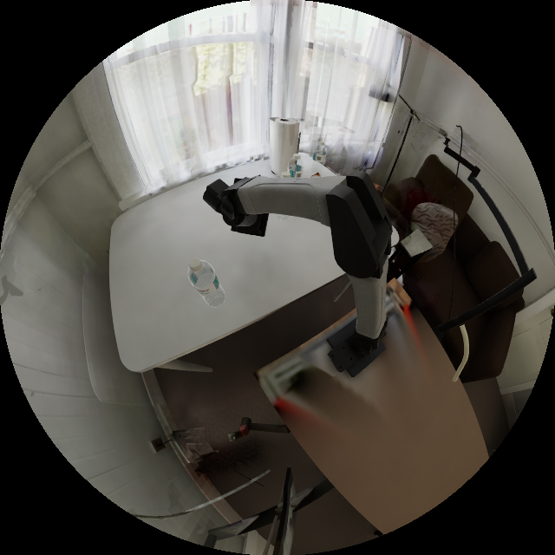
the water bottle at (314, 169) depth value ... 33.2 in
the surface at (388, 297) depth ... 23.9 in
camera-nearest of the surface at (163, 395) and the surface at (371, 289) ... the surface at (371, 289)
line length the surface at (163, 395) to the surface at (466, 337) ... 60.8 in
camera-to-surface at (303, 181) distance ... 9.6 in
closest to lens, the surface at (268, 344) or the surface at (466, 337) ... the surface at (466, 337)
